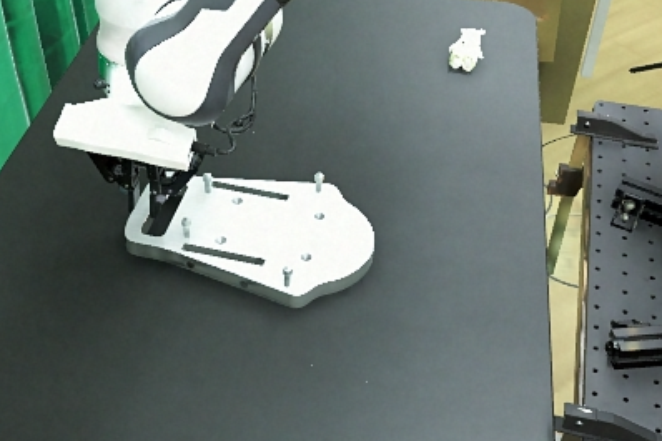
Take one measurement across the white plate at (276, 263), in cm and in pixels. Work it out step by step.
Physical span ≈ 28.0 cm
Opposite edges: (124, 240), (373, 240)
Span in pixels = 373 - 124 = 249 px
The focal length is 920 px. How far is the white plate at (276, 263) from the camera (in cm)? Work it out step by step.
Distance = focal length * physical span / span in pixels = 920 * 28.0 / 249 = 103.5 cm
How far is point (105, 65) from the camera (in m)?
0.90
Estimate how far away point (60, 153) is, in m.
1.19
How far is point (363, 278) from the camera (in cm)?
103.2
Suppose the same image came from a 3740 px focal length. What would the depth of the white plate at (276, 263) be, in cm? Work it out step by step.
Distance = focal length * physical span / span in pixels = 3740 * 28.0 / 249 = 420.6 cm
